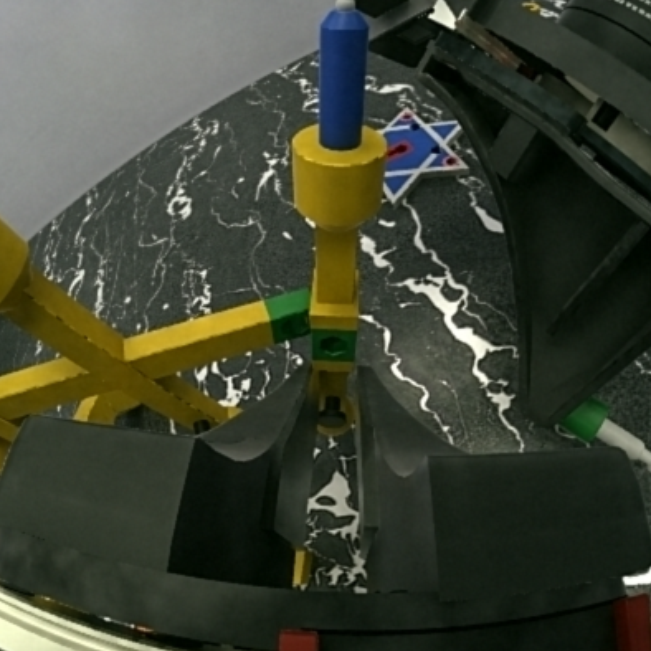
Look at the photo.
Of the spot at pixel (x=263, y=154) and the star at pixel (x=425, y=137), the one farther from the camera is the spot at pixel (x=263, y=154).
Of the spot at pixel (x=493, y=108) and the spot at pixel (x=81, y=280), the camera is farther from the spot at pixel (x=81, y=280).
The spot at pixel (x=539, y=260) lies at a distance from the star at pixel (x=425, y=137) of about 7.9 inches.
